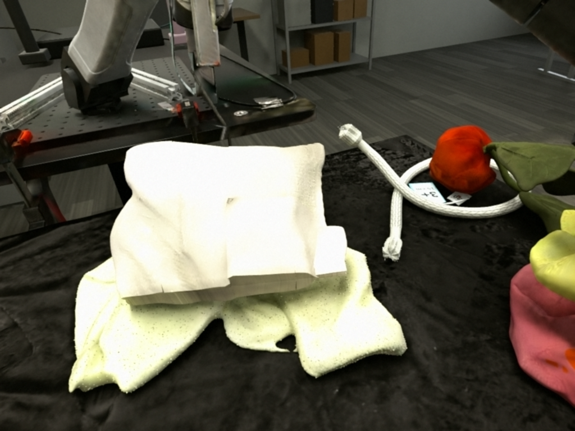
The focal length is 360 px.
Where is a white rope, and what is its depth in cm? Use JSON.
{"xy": [390, 250], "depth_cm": 35.1}
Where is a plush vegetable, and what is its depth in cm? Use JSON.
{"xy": [468, 157], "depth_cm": 40.2}
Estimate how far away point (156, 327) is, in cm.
28.4
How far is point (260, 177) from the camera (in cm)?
31.1
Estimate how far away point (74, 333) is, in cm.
30.4
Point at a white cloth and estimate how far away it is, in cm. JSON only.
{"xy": [171, 233], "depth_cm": 28.1}
